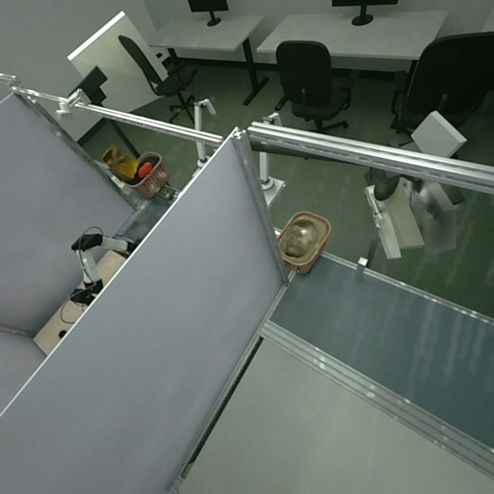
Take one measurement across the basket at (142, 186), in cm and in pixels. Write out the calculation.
Physical span ≈ 31.4 cm
Edge pixels: (135, 192), (161, 158)
Span in pixels = √((161 − 135)² + (192 − 158)²) = 43 px
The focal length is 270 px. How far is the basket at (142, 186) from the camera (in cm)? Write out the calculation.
Distance = focal length × physical span ÷ span in pixels = 270 × 31.4 ÷ 43 = 197.2 cm
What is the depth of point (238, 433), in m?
1.153
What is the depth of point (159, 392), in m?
0.816
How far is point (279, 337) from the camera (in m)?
1.308
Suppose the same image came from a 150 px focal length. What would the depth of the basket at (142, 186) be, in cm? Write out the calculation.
Distance = focal length × physical span ÷ span in pixels = 150 × 31.4 ÷ 43 = 109.5 cm
